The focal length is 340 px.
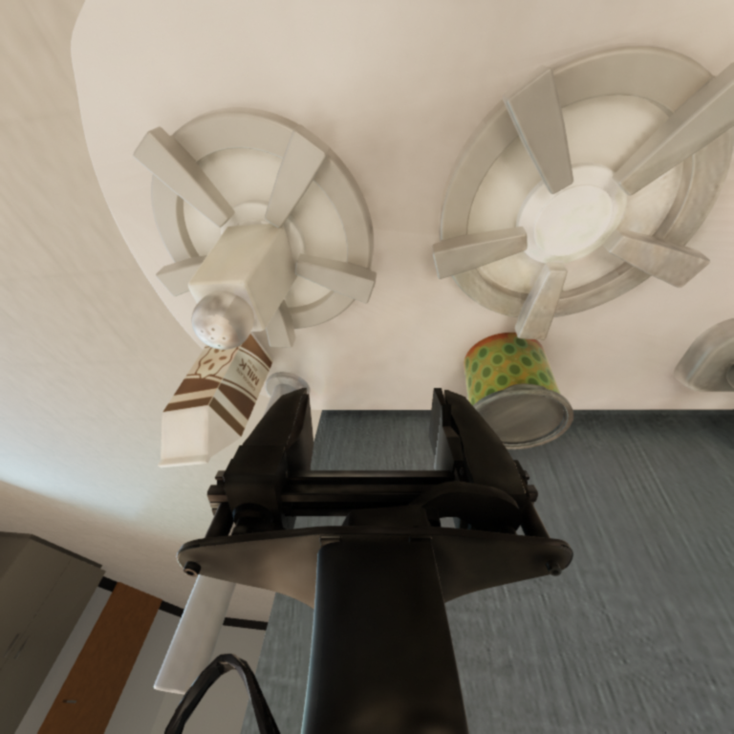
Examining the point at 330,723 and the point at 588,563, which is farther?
the point at 588,563

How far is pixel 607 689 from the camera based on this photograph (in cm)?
17.8

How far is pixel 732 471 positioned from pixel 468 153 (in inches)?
11.33

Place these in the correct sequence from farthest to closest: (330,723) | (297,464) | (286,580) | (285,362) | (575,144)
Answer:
(285,362)
(575,144)
(297,464)
(286,580)
(330,723)

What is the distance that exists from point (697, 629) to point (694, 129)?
0.250 meters

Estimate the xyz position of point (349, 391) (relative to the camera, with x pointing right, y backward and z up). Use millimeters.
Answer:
(-16, -310, -22)

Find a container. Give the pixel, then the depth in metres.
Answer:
(233, 309), 0.151 metres

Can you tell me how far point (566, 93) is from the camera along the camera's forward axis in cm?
14.3

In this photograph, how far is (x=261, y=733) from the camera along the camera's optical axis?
0.215 ft

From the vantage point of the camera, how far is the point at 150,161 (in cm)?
16.6

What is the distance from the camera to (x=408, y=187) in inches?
7.22

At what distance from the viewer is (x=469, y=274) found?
20.7cm

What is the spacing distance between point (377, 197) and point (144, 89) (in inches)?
4.81

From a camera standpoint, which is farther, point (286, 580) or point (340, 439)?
point (340, 439)

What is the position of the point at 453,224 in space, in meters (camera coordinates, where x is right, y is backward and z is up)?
(0.047, -0.186, 0.078)

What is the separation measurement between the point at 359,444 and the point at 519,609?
0.516 ft

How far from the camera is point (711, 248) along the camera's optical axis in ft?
0.621

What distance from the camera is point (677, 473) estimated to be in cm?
24.9
